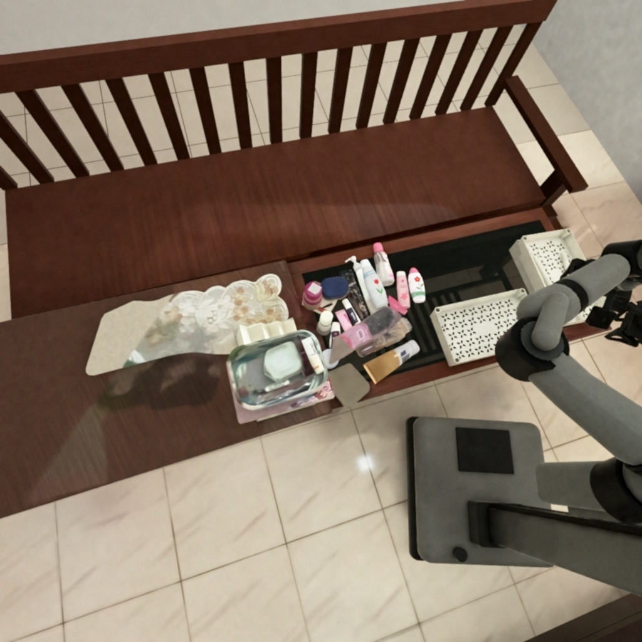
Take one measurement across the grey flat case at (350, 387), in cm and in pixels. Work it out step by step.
Physical size ≈ 11.7 cm
Edges: (334, 369), (360, 399)
Apparent size = sqrt((360 - 334)^2 + (399 - 369)^2) = 40 px
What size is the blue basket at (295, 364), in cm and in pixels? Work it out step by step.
Physical size ≈ 22.2 cm
Edges: (232, 382), (323, 358)
Apparent size = sqrt((323 - 232)^2 + (382 - 358)^2) = 94 px
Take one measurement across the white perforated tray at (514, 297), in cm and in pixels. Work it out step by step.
Physical size ≈ 19.0 cm
Edges: (476, 298), (489, 355)
Apparent size = sqrt((489 - 476)^2 + (355 - 298)^2) = 58 px
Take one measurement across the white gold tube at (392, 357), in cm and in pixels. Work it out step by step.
Physical size ≈ 17.6 cm
Edges: (369, 374), (416, 342)
Apparent size = sqrt((416 - 369)^2 + (374 - 342)^2) = 57 px
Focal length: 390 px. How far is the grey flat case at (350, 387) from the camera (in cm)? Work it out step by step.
Depth = focal length * physical size / apparent size = 390 * 11.7 / 40 = 114.1 cm
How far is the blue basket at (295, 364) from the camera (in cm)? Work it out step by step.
Depth = focal length * physical size / apparent size = 390 * 22.2 / 94 = 92.1 cm
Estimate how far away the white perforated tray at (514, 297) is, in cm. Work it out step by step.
Depth = focal length * physical size / apparent size = 390 * 19.0 / 58 = 127.8 cm
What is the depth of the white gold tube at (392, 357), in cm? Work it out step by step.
Depth = focal length * physical size / apparent size = 390 * 17.6 / 57 = 120.4 cm
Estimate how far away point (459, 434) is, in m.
1.413
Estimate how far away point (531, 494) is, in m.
1.368
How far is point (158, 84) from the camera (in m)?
1.259
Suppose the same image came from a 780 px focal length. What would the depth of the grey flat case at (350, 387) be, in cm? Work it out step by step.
Depth = focal length * physical size / apparent size = 780 * 11.7 / 40 = 228.2 cm
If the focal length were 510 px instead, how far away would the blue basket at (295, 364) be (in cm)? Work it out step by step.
Depth = focal length * physical size / apparent size = 510 * 22.2 / 94 = 120.4 cm
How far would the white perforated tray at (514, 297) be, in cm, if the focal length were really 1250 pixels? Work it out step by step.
Depth = focal length * physical size / apparent size = 1250 * 19.0 / 58 = 409.5 cm
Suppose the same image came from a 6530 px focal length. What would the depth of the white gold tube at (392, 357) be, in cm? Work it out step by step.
Depth = focal length * physical size / apparent size = 6530 * 17.6 / 57 = 2016.3 cm
